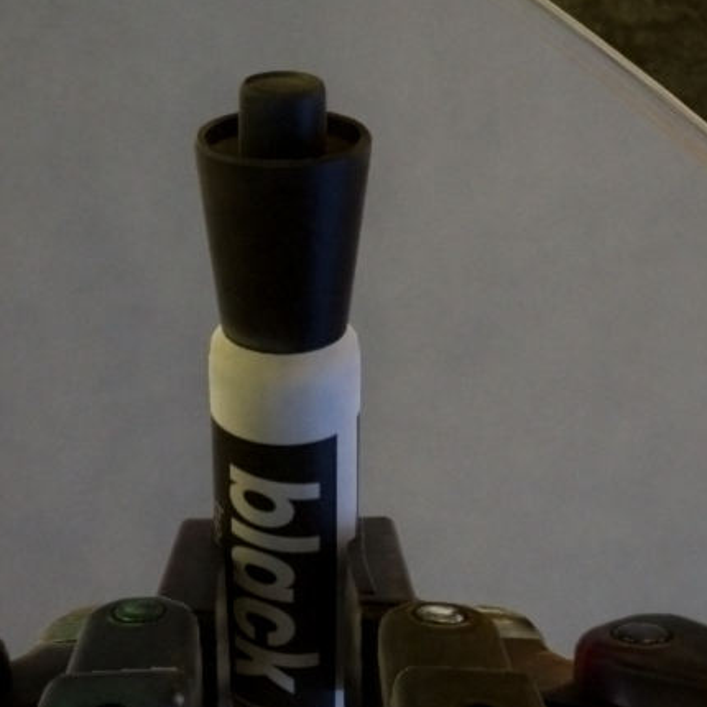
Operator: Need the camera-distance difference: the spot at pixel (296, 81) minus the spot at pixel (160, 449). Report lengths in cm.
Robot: -10.9
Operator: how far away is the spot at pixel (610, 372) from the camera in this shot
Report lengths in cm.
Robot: 24.5
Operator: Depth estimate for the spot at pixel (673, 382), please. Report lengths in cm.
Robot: 24.7
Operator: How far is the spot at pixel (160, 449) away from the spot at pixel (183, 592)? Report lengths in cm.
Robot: 10.6
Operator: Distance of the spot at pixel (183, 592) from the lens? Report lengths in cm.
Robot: 12.9
